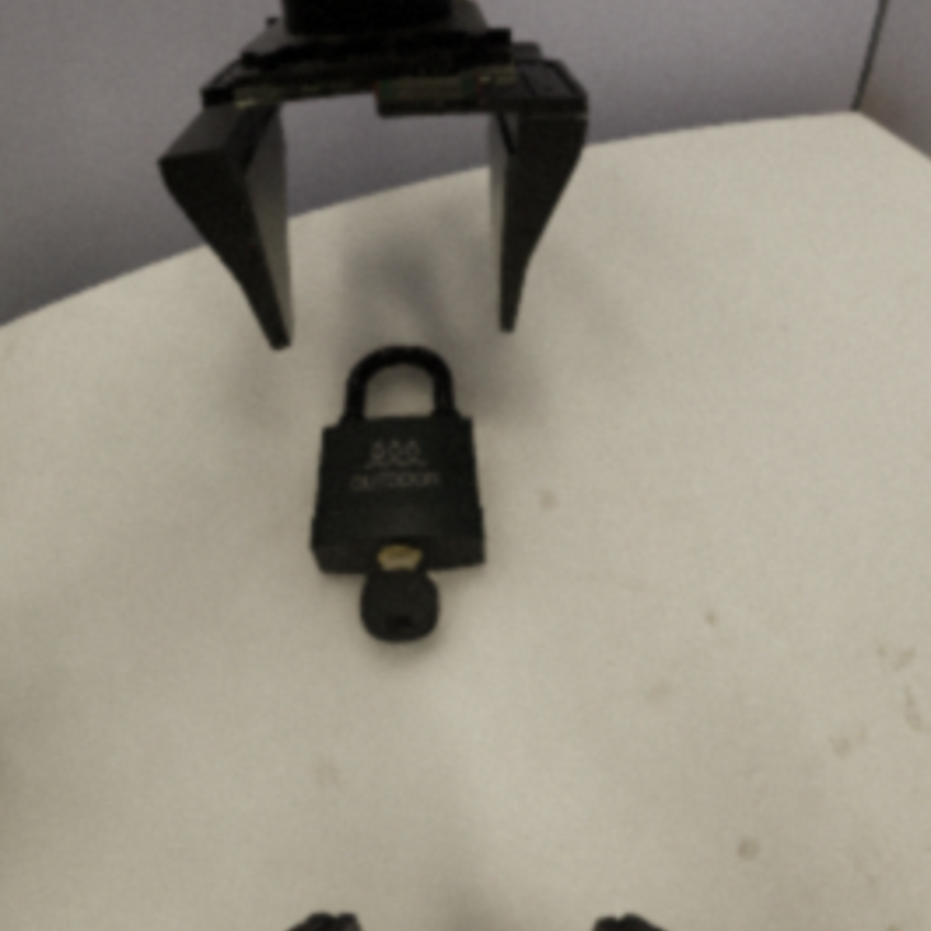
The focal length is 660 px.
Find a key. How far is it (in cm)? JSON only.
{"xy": [414, 589], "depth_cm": 20.1}
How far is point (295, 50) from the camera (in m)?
0.166
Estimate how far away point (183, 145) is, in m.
0.177
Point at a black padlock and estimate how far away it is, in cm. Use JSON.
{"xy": [390, 481], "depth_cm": 21.5}
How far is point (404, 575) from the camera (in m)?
0.204
